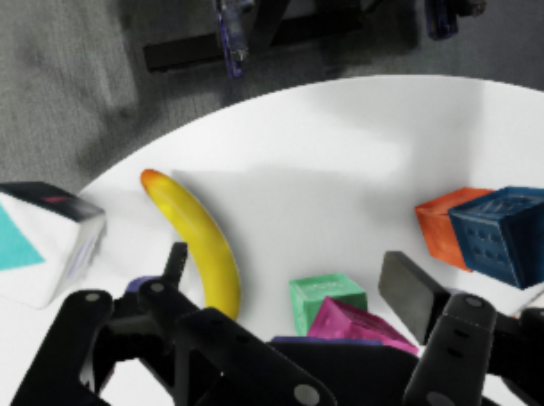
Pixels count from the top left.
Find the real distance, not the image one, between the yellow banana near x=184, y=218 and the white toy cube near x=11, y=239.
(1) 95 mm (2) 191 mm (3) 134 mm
3
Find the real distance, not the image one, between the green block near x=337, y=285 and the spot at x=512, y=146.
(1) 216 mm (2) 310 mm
1
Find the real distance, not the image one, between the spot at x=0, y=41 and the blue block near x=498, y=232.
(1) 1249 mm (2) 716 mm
1
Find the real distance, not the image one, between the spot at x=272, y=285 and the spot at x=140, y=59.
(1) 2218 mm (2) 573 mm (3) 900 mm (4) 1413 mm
3
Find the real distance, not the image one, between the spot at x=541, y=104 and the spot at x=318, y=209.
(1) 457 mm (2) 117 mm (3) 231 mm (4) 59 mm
3
